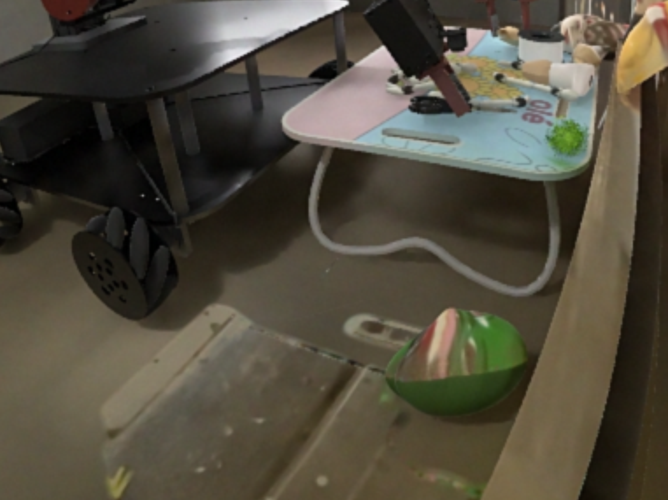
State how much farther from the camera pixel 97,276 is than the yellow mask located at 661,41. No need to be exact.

19 cm

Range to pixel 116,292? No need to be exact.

67 cm

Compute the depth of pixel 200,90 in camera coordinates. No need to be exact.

109 cm

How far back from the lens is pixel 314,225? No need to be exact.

82 cm

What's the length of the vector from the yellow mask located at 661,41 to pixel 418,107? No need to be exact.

31 cm

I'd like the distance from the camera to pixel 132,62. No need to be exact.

70 cm

